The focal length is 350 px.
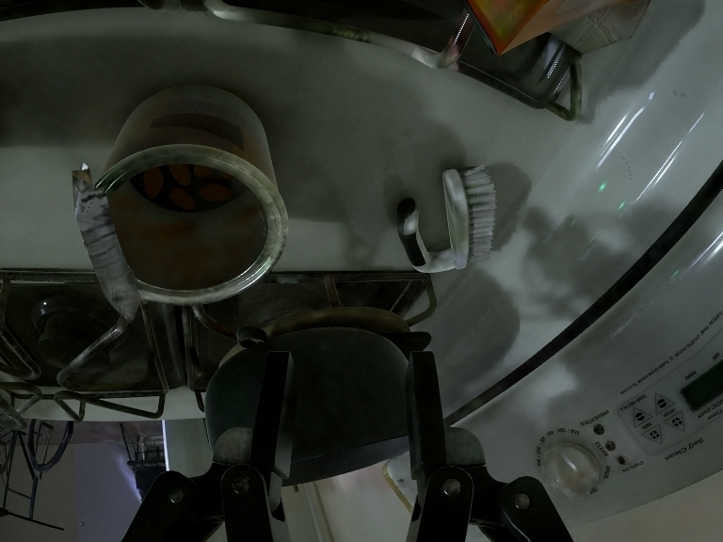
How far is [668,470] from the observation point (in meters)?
0.159

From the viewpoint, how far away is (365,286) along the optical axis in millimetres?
345

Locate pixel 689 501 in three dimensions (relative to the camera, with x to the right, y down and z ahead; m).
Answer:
(0.426, 0.299, 0.246)

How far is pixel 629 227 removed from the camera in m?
0.216

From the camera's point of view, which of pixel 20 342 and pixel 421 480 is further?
pixel 20 342

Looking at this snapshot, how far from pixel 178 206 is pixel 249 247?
58mm

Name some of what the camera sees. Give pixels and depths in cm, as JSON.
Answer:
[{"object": "white scrub brush", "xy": [473, 196], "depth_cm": 21.7}, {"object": "oven knob", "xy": [566, 468], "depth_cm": 21.6}, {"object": "open can", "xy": [189, 263], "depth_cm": 16.8}, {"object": "grate", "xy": [101, 342], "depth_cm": 19.6}]

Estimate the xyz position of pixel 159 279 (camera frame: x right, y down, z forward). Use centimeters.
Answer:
(-9.7, 0.4, 15.2)

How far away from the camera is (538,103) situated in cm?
19.4

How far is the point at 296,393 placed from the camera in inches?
4.54

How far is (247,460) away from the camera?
0.276 feet

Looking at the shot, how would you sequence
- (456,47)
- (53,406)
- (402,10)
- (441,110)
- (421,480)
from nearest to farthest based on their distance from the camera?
(421,480) → (456,47) → (402,10) → (441,110) → (53,406)

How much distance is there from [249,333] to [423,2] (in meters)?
0.215

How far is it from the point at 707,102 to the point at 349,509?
1571mm

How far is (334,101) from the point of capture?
0.557ft

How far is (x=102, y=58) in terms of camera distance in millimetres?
108

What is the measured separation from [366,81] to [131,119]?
11.6 cm

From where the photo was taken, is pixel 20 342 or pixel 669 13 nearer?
pixel 669 13
